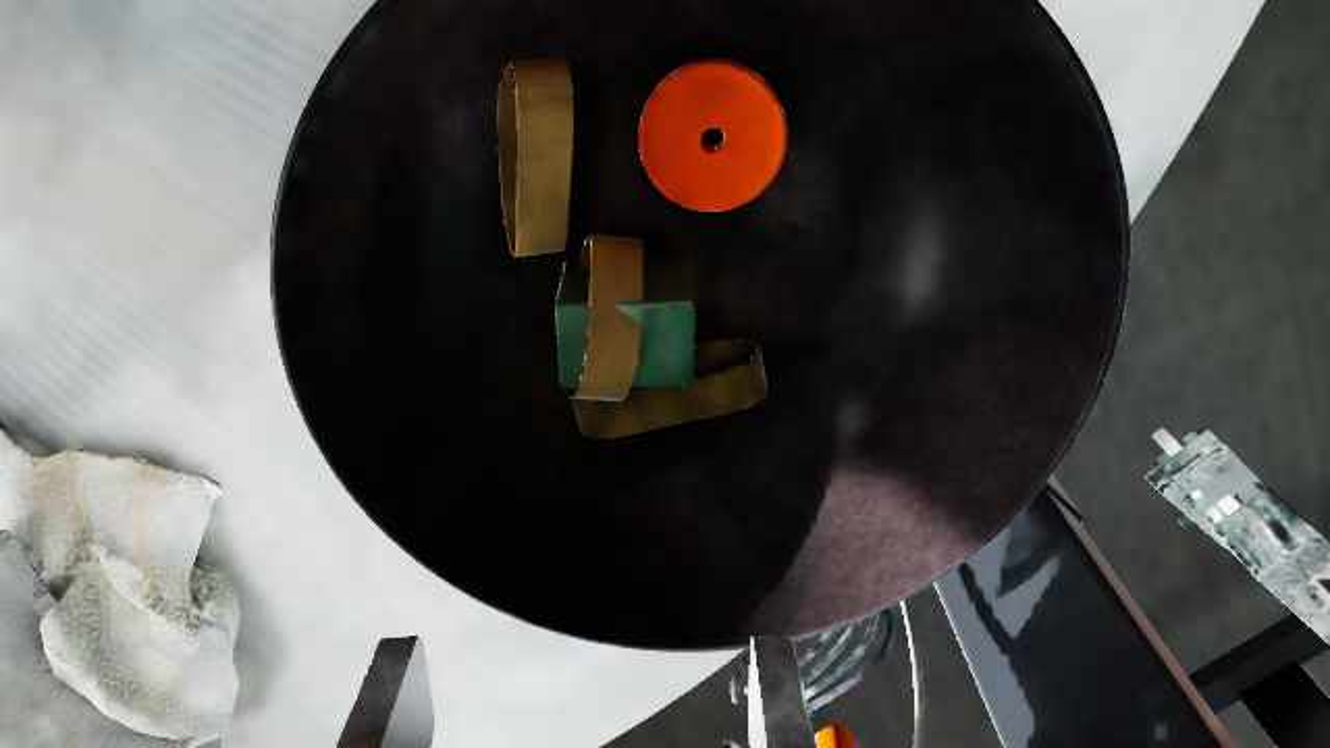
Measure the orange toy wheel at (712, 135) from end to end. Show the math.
True size ≈ 3.7 cm
Edges: (712, 58), (712, 211)
Size in pixels = 211 - 58 = 153 px
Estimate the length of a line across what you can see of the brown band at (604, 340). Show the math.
True size ≈ 4.0 cm
Edges: (600, 398), (612, 237)
Size in pixels = √((612 - 600)² + (398 - 237)²) = 161 px
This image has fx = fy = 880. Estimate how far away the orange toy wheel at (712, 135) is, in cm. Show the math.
Depth = focal length × true size / size in pixels = 880 × 3.7 / 153 = 21.3 cm
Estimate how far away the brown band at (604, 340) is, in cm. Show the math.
Depth = focal length × true size / size in pixels = 880 × 4.0 / 161 = 21.9 cm
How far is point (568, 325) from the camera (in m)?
0.211
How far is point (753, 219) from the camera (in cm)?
23.1
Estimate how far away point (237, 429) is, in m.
0.263
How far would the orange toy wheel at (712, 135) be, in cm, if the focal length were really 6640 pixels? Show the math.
Depth = focal length × true size / size in pixels = 6640 × 3.7 / 153 = 160.6 cm
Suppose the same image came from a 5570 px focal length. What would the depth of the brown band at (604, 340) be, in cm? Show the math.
Depth = focal length × true size / size in pixels = 5570 × 4.0 / 161 = 138.4 cm
